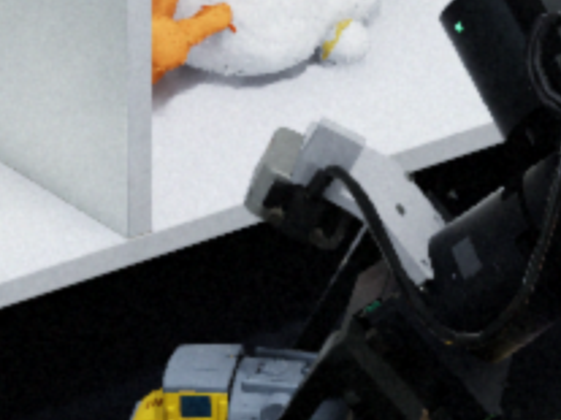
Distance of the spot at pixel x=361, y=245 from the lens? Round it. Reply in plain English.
I'd say 2.5m.

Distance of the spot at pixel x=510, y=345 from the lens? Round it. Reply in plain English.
I'd say 2.5m.

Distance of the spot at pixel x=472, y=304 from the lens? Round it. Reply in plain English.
I'd say 2.5m.

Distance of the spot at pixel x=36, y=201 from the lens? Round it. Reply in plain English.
I'd say 2.6m.

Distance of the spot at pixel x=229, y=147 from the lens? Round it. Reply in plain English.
I'd say 2.7m.

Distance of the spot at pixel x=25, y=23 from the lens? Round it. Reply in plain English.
I'd say 2.6m.

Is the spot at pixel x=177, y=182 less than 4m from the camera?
yes

